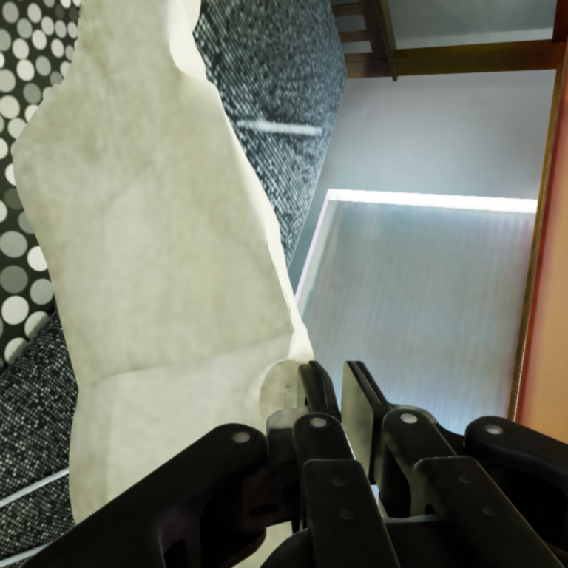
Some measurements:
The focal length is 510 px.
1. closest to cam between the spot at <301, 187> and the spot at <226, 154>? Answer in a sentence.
The spot at <226, 154> is closer.
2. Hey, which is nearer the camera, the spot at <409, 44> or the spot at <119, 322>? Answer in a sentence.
The spot at <119, 322> is closer.
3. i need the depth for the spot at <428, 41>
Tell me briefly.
Estimated at 175.8 centimeters.
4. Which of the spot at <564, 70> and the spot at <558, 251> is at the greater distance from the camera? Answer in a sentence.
The more distant is the spot at <564, 70>.
